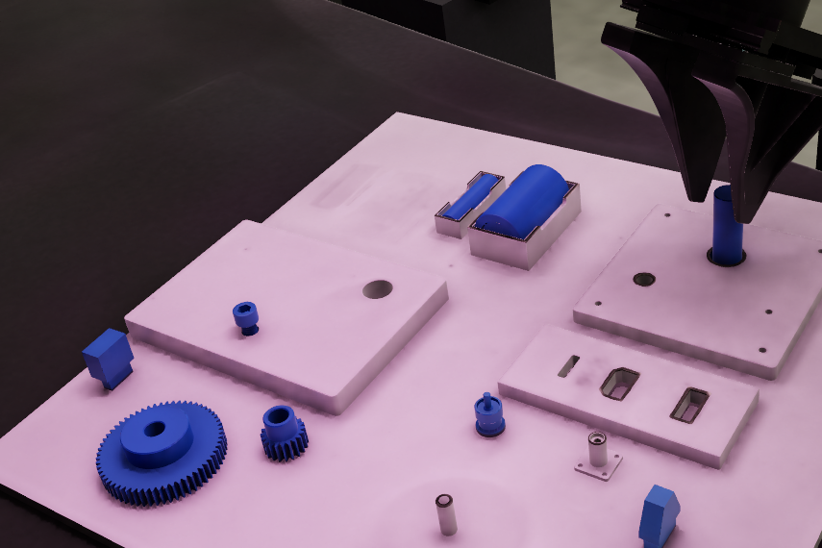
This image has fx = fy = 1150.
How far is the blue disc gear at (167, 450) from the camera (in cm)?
53.5
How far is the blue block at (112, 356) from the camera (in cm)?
57.5
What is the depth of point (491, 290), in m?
0.65
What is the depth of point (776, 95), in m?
0.56
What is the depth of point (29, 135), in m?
0.88
